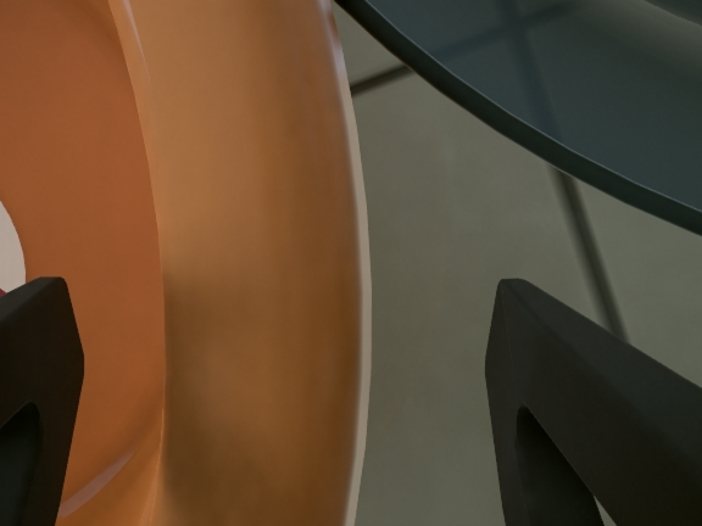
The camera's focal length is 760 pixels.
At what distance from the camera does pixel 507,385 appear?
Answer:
0.083 metres.
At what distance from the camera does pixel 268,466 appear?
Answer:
0.085 metres.
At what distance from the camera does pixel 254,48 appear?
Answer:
0.081 metres.
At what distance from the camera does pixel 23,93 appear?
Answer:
0.208 metres.
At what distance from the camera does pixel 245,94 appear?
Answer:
0.081 metres.
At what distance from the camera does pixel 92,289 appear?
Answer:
0.210 metres.
